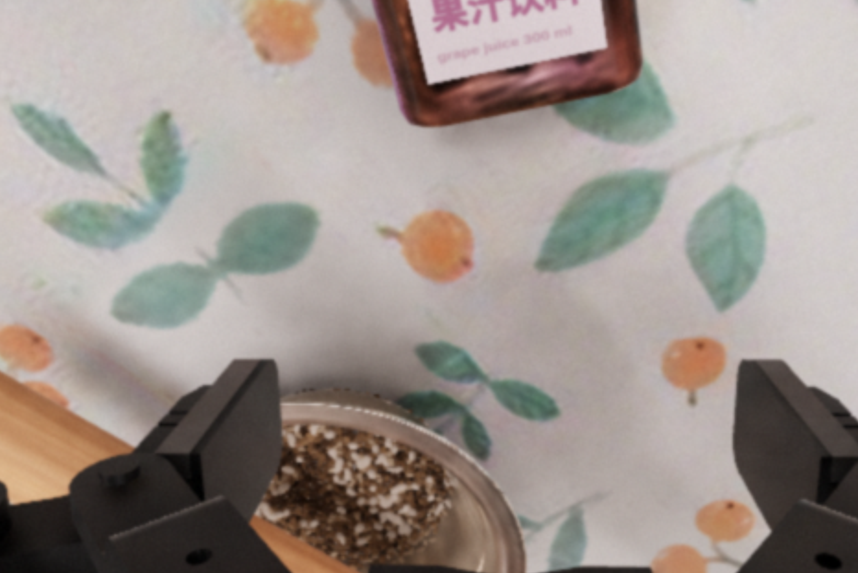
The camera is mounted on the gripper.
Operator: Compare the spot at x=78, y=295 and the steel bowl located at x=486, y=520: which is nearer the fingertips? Reply in plain English.
Robot: Given the spot at x=78, y=295 and the steel bowl located at x=486, y=520, the closer one to the gripper is the steel bowl located at x=486, y=520.
Operator: how far ahead along the gripper direction is the spot at x=339, y=424
Reply in plain English.
Robot: Moving straight along its axis, the tool tip reaches the level of the spot at x=339, y=424 after 0.066 meters.
Operator: Give the lateral move that would center the gripper on the spot at x=339, y=424. Reply in plain English.
Robot: Compared with the fingertips, the spot at x=339, y=424 sits off to the side by 0.048 meters to the left.
